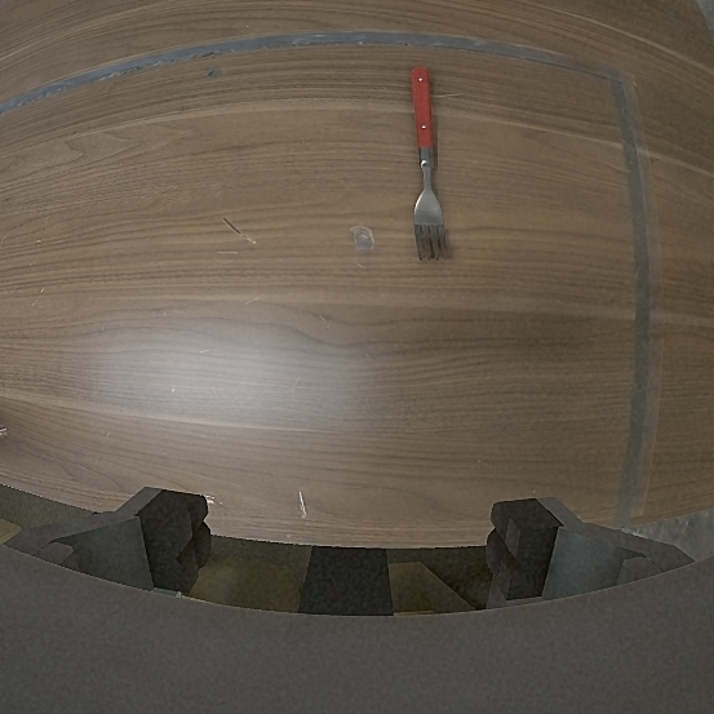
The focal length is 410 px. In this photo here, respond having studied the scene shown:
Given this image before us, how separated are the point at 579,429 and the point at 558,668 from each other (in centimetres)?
36.1

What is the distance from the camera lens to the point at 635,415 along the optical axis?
333 mm

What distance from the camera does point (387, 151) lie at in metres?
0.321

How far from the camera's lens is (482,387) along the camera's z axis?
333mm

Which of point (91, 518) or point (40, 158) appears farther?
point (40, 158)

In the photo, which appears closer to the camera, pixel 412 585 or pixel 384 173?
pixel 384 173

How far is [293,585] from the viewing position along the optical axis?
1.214 metres

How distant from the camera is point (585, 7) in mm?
303

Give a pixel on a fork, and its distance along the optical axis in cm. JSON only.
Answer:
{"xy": [433, 213], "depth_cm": 32.2}

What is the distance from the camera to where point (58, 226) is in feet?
1.077

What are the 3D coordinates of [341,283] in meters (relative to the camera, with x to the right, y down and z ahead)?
(-0.013, -0.059, 0.329)

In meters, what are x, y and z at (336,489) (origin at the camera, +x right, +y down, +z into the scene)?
(-0.018, 0.114, 0.340)

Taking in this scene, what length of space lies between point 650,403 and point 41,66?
79.4 cm

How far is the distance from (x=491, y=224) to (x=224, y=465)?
0.310 meters

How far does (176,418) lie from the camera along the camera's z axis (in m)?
0.338

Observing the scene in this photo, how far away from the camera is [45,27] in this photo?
0.310 meters

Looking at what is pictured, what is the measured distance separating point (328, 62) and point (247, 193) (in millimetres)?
150

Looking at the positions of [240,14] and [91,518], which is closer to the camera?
[91,518]
